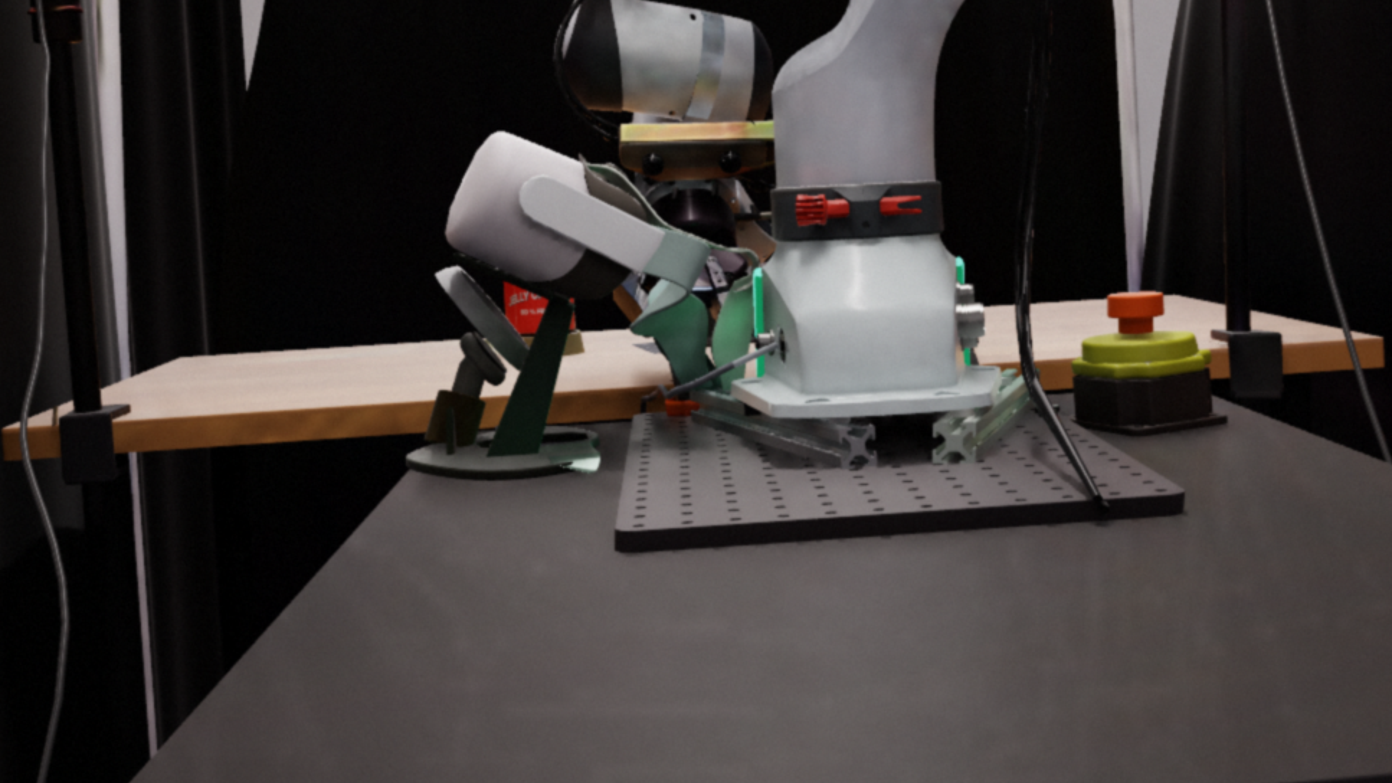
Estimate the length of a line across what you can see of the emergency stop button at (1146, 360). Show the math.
Actual size ≈ 10.3 cm
Edge pixels: (1146, 292), (1146, 436)
Size in the image = 436 - 292 = 144 px
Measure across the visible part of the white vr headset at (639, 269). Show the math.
Actual size ≈ 23.5 cm
Edge pixels: (469, 167), (751, 337)
Size in the image = sqrt((751 - 469)^2 + (337 - 167)^2) = 329 px
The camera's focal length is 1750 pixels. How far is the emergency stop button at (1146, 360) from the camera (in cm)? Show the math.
Depth = focal length * actual size / size in the image = 1750 * 10.3 / 144 = 125.2 cm
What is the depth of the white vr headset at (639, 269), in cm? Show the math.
Depth = focal length * actual size / size in the image = 1750 * 23.5 / 329 = 125.0 cm
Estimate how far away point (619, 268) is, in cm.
117.5
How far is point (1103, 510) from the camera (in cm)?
92.2
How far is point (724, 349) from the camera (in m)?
1.253
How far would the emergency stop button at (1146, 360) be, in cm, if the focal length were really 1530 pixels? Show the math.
Depth = focal length * actual size / size in the image = 1530 * 10.3 / 144 = 109.4 cm
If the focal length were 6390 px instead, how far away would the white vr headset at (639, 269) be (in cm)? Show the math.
Depth = focal length * actual size / size in the image = 6390 * 23.5 / 329 = 456.4 cm
